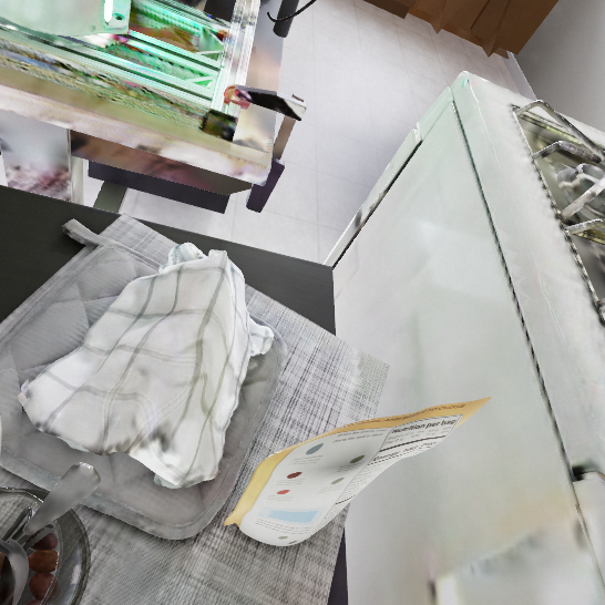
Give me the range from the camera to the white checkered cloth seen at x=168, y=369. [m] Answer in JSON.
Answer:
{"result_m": 0.317}
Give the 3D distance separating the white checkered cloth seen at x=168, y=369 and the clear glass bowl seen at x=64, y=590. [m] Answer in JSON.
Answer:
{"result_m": 0.130}
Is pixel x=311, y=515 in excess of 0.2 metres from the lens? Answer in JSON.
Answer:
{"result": true}
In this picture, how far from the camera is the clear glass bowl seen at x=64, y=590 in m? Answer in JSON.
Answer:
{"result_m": 0.238}
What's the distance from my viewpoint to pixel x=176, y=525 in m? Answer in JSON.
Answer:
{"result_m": 0.339}
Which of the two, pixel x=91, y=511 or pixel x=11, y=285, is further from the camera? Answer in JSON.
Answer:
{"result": "pixel x=11, y=285"}
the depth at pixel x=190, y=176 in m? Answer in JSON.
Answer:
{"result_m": 0.656}
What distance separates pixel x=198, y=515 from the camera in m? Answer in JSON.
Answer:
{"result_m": 0.348}
